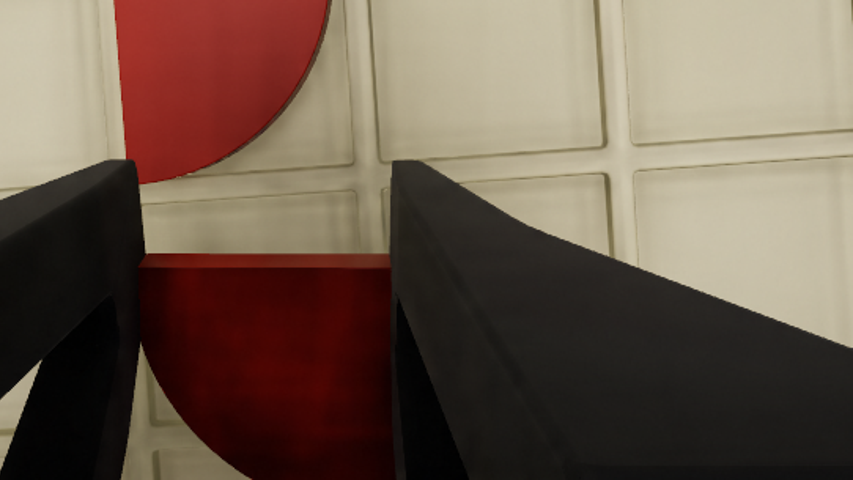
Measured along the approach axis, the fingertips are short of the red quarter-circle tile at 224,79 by 28 millimetres.
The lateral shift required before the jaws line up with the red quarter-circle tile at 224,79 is 7 millimetres left.
